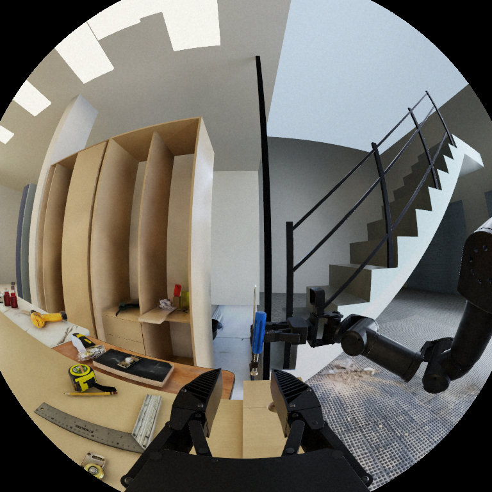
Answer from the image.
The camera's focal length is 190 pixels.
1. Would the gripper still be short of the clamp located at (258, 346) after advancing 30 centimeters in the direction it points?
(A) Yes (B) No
(B)
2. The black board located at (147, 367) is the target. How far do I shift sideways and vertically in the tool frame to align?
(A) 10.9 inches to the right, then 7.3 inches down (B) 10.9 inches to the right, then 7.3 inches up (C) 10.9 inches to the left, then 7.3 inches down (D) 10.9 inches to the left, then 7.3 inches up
(C)
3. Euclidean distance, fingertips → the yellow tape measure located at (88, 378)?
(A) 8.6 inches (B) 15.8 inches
(B)
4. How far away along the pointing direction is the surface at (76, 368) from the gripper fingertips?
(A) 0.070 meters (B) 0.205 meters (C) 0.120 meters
(C)
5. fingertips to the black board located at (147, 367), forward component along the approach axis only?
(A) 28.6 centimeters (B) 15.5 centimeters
(A)
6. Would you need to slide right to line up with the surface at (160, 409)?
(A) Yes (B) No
(B)
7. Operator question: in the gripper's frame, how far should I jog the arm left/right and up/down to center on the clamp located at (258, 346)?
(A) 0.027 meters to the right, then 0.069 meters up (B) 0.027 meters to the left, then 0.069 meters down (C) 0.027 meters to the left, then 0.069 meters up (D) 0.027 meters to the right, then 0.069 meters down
(D)
